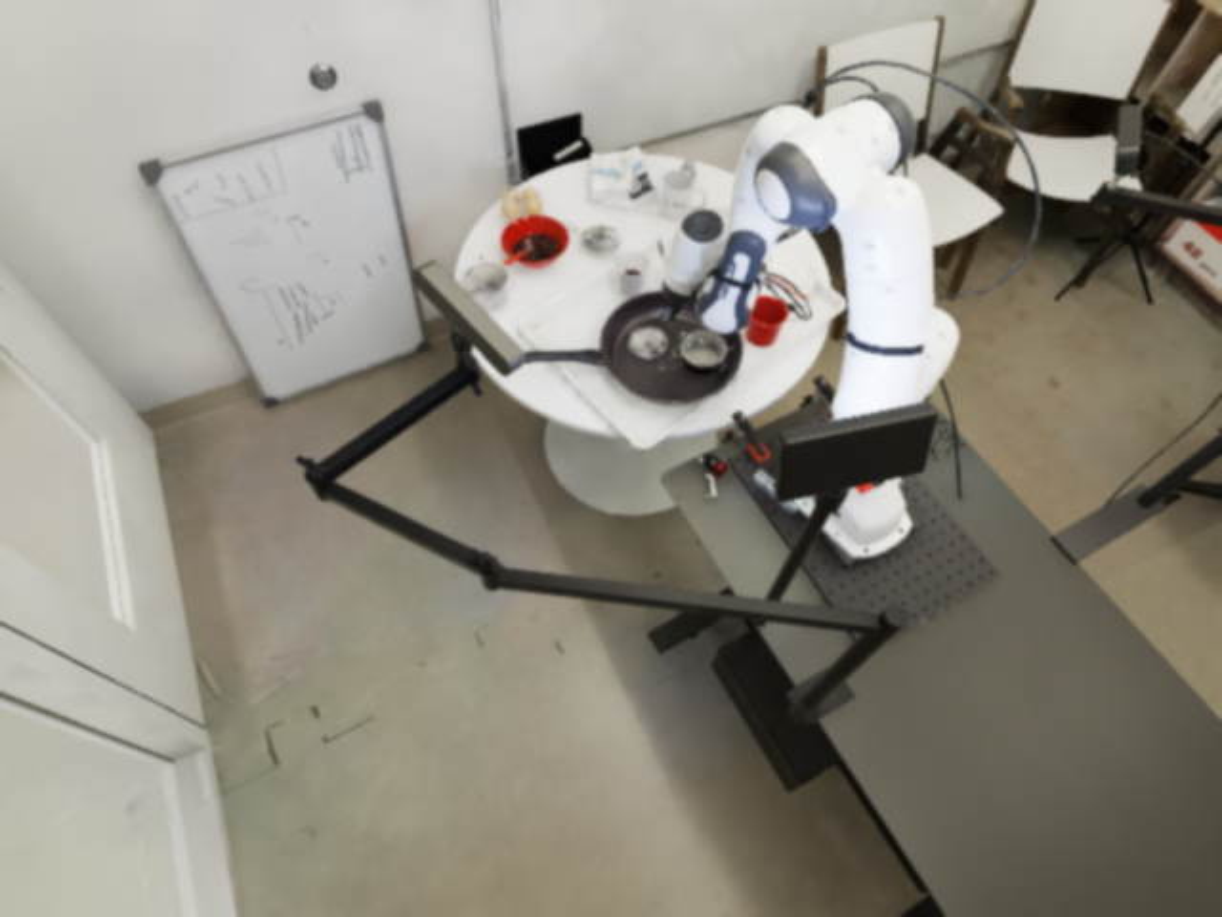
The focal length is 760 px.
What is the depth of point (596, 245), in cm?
190.1
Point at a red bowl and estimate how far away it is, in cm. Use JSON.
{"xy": [527, 224], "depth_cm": 188.1}
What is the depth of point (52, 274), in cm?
191.0
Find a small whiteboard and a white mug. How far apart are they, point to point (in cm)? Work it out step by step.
Small whiteboard: pixel (281, 214), depth ≈ 200.5 cm
White mug: pixel (676, 182), depth ≈ 194.0 cm
Offset across the image ≈ 103.5 cm
Depth offset = 200.5 - 194.0 = 6.5 cm
Total distance = √(offset across the image² + depth offset²) = √(103.5² + 6.5²) = 103.7 cm
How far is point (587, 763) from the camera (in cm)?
196.4
